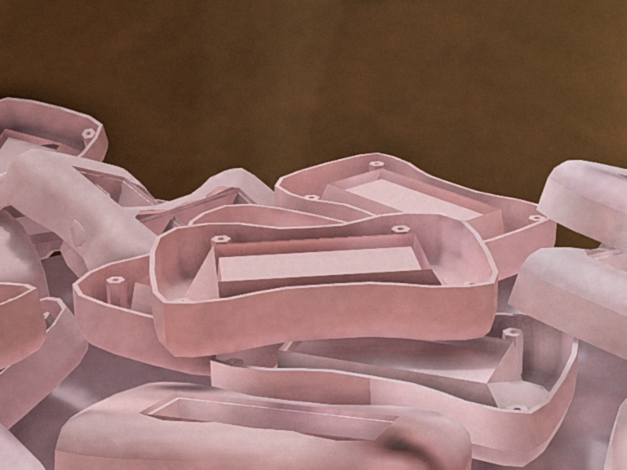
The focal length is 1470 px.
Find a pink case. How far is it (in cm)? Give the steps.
Position in the image: (260, 269)
Endpoints: (151, 293), (497, 271)
Apparent size = sqrt((497 - 151)**2 + (293 - 271)**2) = 347 px
True size ~ 8.9 cm
Distance = focal length * true size / apparent size = 1470 * 8.9 / 347 = 37.7 cm
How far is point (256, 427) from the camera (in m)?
0.305
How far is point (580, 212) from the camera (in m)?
0.401
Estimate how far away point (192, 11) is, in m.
0.574
